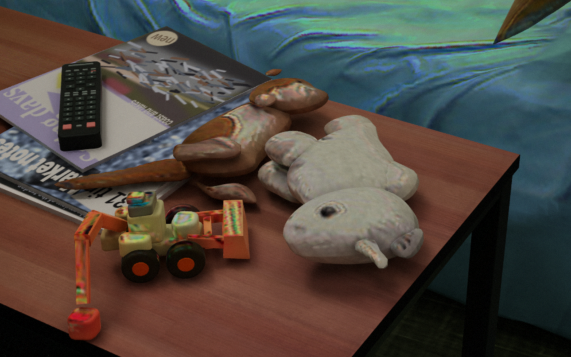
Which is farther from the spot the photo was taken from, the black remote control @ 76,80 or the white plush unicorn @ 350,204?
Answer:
the black remote control
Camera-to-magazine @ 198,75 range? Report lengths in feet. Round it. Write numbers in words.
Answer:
four feet
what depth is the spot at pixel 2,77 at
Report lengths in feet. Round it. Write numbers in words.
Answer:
four feet
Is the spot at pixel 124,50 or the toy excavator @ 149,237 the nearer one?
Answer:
the toy excavator @ 149,237
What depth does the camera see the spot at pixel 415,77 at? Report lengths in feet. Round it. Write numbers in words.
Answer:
four feet
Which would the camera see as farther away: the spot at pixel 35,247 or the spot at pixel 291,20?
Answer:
the spot at pixel 291,20
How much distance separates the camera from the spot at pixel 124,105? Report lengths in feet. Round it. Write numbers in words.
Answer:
four feet
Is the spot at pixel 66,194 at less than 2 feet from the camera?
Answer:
nope
